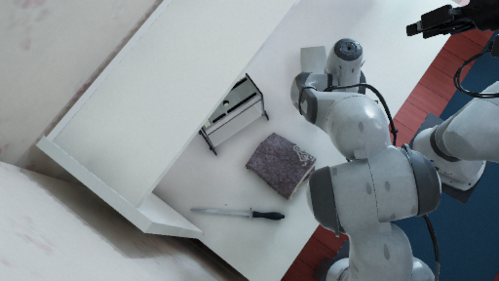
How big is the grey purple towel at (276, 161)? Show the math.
Physical size ≈ 19.2 cm
Edge pixels: (257, 148), (305, 182)
Size in the image = sqrt((305 - 257)^2 + (182 - 148)^2) = 59 px
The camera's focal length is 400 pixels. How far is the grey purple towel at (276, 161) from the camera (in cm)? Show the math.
Depth = focal length * physical size / size in the image = 400 * 19.2 / 59 = 130.2 cm
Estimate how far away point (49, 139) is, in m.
0.822
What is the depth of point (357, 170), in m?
0.654
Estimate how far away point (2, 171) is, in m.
0.729
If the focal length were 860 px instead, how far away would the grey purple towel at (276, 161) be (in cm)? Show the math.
Depth = focal length * physical size / size in the image = 860 * 19.2 / 59 = 279.9 cm
